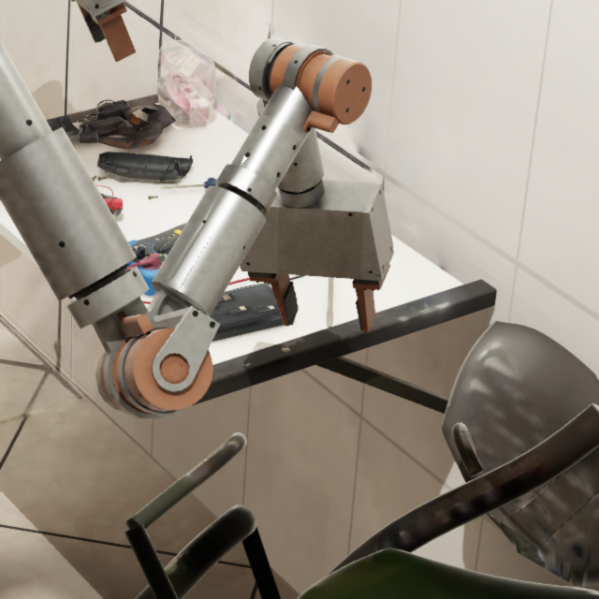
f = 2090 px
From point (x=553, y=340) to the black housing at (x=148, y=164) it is 0.56 metres.
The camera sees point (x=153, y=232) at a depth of 2.40 metres.
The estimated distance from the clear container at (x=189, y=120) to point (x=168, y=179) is 0.15 metres.
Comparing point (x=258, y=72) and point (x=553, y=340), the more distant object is point (x=553, y=340).
